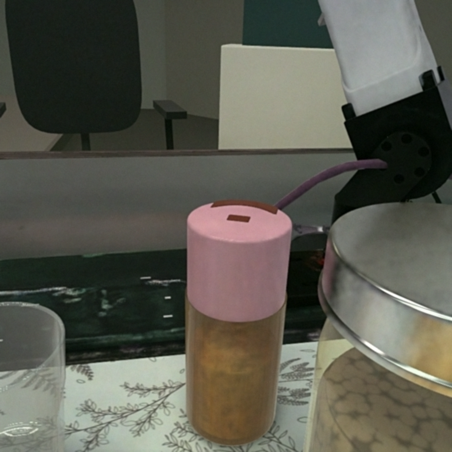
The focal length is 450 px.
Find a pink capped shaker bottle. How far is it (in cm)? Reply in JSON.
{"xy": [234, 351], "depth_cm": 19.5}
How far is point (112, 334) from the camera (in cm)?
30.1
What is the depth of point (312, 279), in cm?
35.4
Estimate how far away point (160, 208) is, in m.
0.521
